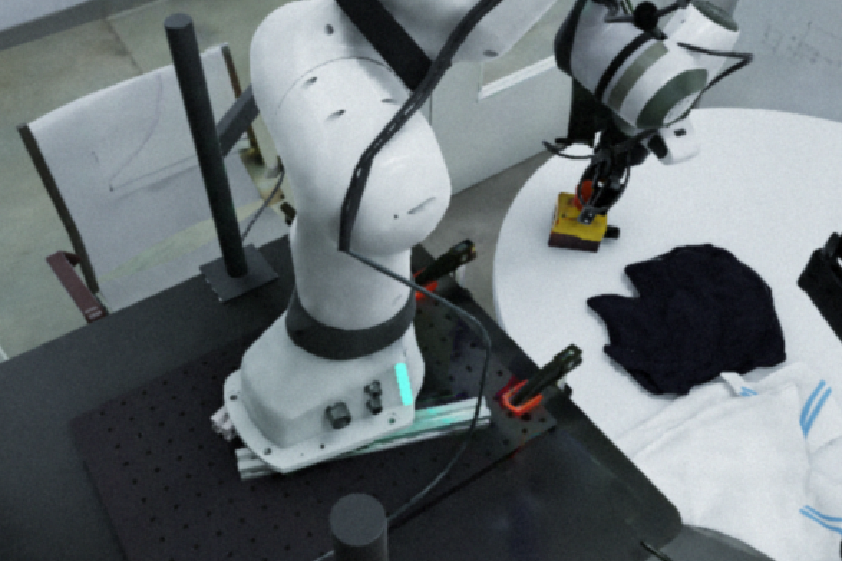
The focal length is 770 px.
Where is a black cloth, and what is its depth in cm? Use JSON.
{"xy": [697, 314], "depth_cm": 108.9}
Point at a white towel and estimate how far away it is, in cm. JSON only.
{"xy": [768, 423], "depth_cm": 97.6}
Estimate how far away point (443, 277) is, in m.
0.995
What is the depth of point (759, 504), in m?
0.907
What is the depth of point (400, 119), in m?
0.502
